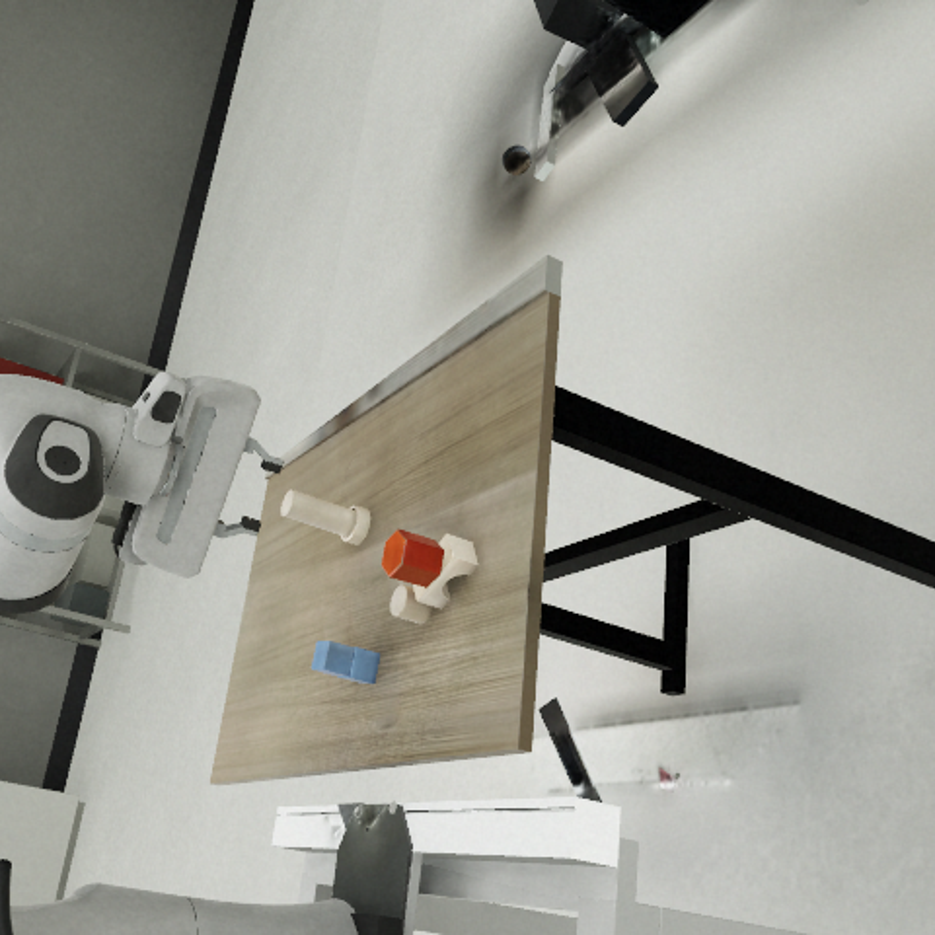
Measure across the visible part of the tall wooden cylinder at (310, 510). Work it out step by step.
Actual size ≈ 8.2 cm
Endpoints: (282, 501), (356, 525)
Apparent size = √((356 − 282)² + (525 − 501)²) = 78 px
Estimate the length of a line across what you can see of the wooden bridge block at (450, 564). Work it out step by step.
Actual size ≈ 6.8 cm
Endpoints: (427, 605), (466, 539)
Apparent size = √((466 − 427)² + (605 − 539)²) = 77 px
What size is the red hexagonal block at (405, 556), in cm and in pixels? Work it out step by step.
Actual size ≈ 5.2 cm
Endpoints: (384, 550), (442, 566)
Apparent size = √((442 − 384)² + (566 − 550)²) = 60 px
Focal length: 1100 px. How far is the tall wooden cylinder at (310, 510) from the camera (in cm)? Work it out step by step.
Depth = focal length × actual size / apparent size = 1100 × 8.2 / 78 = 115.6 cm
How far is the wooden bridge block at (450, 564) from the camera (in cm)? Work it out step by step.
Depth = focal length × actual size / apparent size = 1100 × 6.8 / 77 = 97.1 cm
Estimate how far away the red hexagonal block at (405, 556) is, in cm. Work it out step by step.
Depth = focal length × actual size / apparent size = 1100 × 5.2 / 60 = 95.3 cm
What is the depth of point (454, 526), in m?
1.001
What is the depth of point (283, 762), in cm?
117.3
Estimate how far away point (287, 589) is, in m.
1.315
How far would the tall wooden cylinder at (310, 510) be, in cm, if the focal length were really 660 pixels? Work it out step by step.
Depth = focal length × actual size / apparent size = 660 × 8.2 / 78 = 69.4 cm
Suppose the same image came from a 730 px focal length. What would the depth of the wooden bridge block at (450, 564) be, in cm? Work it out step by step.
Depth = focal length × actual size / apparent size = 730 × 6.8 / 77 = 64.5 cm
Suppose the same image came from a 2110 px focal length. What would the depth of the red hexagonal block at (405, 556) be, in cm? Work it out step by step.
Depth = focal length × actual size / apparent size = 2110 × 5.2 / 60 = 182.9 cm
